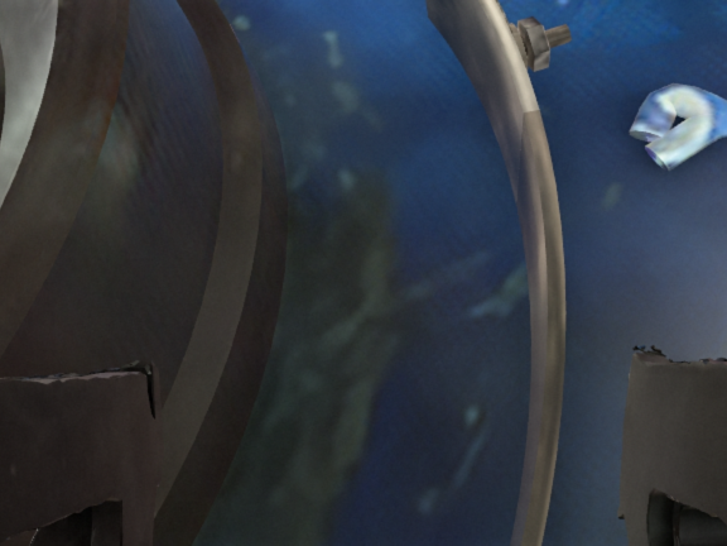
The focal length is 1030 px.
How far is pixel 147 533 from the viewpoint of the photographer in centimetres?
8.7

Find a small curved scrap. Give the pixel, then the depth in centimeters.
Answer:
[653,128], 20.9 centimeters

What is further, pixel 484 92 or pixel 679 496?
pixel 484 92

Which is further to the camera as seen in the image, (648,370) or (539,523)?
(539,523)

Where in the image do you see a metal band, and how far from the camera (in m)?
(473,22), 0.191 m

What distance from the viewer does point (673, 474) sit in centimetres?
7.2

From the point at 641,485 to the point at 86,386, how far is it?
0.142 feet

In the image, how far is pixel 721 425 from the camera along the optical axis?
6.1 centimetres

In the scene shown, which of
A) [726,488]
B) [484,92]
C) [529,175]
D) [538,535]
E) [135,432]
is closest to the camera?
[726,488]

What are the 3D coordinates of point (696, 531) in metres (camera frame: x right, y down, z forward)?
(0.025, 0.020, 0.078)

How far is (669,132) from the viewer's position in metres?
0.208

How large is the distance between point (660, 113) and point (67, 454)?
170mm

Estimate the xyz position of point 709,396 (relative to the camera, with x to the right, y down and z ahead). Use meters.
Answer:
(0.021, 0.008, 0.063)

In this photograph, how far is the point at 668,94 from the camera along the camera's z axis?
0.213 metres

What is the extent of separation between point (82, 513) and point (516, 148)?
0.395ft

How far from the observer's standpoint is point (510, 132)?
188mm

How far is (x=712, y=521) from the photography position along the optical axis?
78 mm

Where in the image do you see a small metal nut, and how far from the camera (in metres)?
[543, 47], 0.190 metres

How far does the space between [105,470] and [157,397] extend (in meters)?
0.016

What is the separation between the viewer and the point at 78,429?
7.0cm
